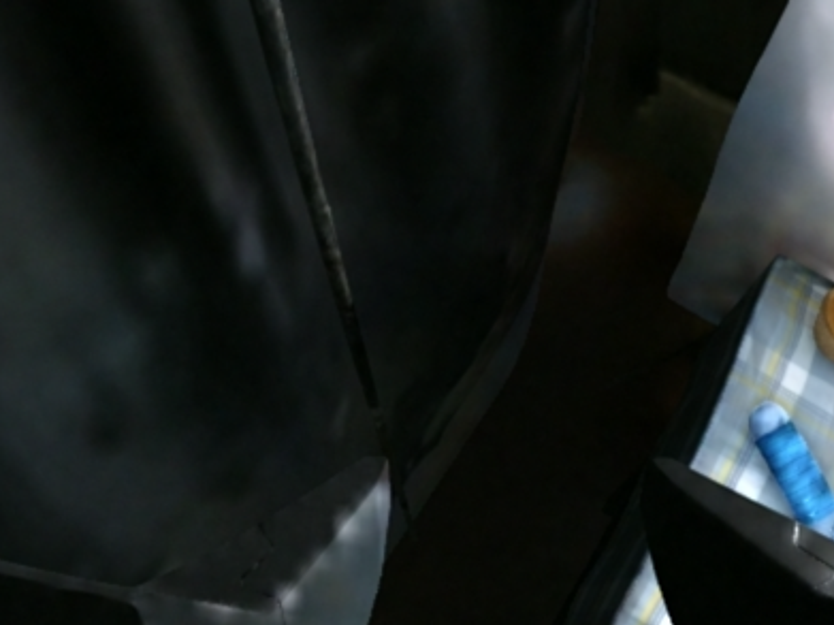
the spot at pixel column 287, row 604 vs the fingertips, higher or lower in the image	Lower.
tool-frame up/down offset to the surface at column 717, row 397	11.5 cm down.
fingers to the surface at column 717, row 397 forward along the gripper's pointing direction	32.8 cm.
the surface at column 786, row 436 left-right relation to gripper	Right.
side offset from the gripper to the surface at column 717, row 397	19.4 cm right.
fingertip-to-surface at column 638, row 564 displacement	12.0 cm right, 20.8 cm down, 24.2 cm forward.
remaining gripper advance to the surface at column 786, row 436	27.2 cm.
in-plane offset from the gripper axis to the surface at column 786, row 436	23.1 cm right, 12.3 cm down.
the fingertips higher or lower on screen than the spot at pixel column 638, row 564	Higher.
